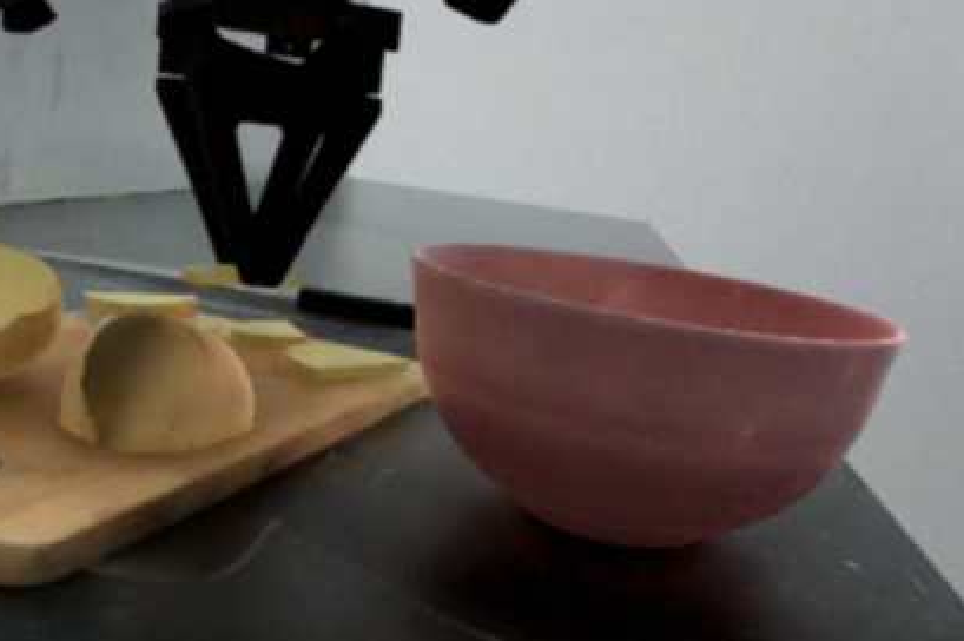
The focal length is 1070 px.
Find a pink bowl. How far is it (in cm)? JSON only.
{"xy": [724, 430], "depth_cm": 26.9}
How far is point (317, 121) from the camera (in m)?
0.377
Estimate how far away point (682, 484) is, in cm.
27.8
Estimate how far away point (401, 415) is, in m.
0.420
